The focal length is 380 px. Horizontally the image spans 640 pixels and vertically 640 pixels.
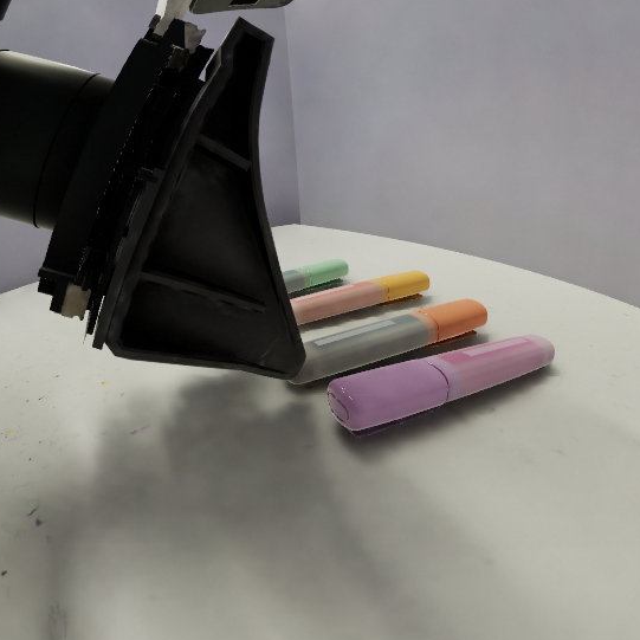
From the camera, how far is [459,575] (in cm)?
7.4

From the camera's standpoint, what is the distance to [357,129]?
0.574 metres

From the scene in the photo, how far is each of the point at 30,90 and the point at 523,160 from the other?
0.422 m

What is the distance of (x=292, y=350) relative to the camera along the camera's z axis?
0.475ft

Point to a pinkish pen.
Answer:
(340,297)

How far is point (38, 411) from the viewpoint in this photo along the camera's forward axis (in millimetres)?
151

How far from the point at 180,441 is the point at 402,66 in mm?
544

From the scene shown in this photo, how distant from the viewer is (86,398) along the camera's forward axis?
162 millimetres

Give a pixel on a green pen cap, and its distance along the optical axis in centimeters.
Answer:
(318, 275), 29.8 centimeters

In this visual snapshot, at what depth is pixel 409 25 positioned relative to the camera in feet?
1.335

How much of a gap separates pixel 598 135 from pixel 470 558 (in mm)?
379

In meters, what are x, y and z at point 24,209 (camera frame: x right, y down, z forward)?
(-0.088, -0.037, 0.087)

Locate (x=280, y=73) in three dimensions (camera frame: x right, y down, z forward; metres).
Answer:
(-0.069, -0.526, 0.687)

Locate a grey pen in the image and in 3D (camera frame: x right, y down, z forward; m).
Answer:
[324,360], at (0.002, 0.017, 0.162)

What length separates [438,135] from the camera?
44.1 centimetres

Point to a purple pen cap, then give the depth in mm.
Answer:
(394,390), 125 mm

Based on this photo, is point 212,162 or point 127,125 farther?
point 212,162

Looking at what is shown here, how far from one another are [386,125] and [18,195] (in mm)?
537

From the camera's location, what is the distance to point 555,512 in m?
0.088

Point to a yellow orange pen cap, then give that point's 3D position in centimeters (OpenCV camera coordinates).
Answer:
(407, 288), at (6.0, -2.3, 25.6)

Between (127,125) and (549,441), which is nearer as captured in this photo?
(127,125)

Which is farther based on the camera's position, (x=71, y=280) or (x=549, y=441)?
(x=549, y=441)

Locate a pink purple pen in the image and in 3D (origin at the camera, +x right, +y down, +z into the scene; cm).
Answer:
[467, 364], at (5.8, 1.6, 14.0)
